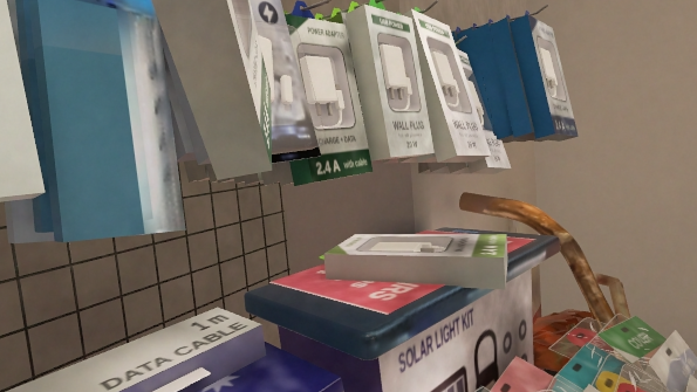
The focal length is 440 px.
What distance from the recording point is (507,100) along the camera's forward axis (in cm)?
68.3

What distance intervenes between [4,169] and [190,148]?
146 mm

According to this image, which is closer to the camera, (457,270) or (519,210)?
(457,270)

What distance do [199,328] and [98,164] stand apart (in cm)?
15.5

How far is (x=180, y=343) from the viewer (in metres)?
0.331

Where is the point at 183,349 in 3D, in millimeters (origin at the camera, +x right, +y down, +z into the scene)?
(-124, 115, 322)

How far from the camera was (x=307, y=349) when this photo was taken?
0.412 meters

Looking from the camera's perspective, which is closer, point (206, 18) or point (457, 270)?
point (206, 18)

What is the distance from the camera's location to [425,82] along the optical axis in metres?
0.559

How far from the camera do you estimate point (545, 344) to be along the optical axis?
1.231 metres

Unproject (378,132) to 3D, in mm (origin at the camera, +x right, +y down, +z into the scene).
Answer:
(32, -68, 473)

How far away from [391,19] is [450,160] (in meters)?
0.187

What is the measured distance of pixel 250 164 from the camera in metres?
0.206

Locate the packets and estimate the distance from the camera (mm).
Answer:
(665, 360), 439 mm

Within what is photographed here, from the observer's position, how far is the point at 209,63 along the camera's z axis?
0.570 feet

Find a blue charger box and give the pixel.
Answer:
(537,75)

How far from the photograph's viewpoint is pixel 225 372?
33.1 cm

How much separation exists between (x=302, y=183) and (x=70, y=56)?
8.53 inches
